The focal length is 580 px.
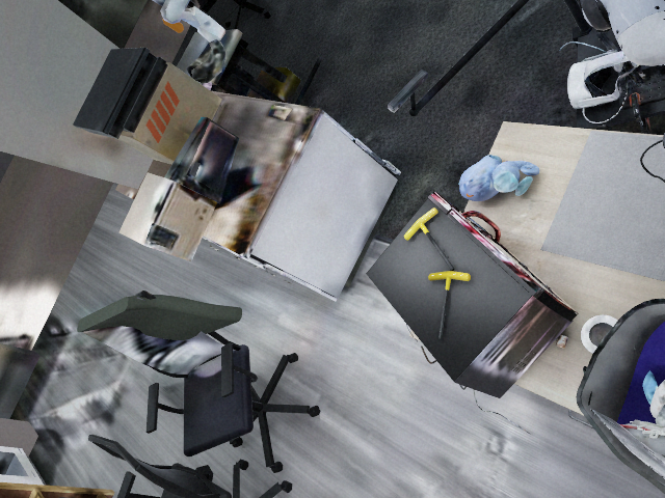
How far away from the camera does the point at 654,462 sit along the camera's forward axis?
117.0cm

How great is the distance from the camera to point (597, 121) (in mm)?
1935

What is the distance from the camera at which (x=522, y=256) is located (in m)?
1.80

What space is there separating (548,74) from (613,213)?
1.62m

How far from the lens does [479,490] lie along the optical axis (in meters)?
2.50

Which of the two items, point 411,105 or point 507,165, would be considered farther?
point 411,105

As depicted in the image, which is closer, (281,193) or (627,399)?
(627,399)

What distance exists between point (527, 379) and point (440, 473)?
1.18 meters

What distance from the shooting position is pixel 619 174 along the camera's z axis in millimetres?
1696

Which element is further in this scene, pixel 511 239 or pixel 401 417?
pixel 401 417

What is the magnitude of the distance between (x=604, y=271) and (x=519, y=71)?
1.87 meters

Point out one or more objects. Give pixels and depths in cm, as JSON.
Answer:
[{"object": "dark grey box", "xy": [507, 340], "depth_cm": 149.5}, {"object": "large hex key", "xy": [446, 275], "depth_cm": 159.6}, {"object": "blue plush toy", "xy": [479, 174], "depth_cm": 187.8}]

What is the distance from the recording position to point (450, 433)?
267.3cm

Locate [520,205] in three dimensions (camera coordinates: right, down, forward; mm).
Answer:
(607, -140, 1875)

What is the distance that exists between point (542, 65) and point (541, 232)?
5.405 feet

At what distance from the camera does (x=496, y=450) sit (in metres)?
2.51

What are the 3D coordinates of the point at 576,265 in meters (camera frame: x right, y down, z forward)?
(0.709, 0.047, 1.686)

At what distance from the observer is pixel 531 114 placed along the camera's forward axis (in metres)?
3.01
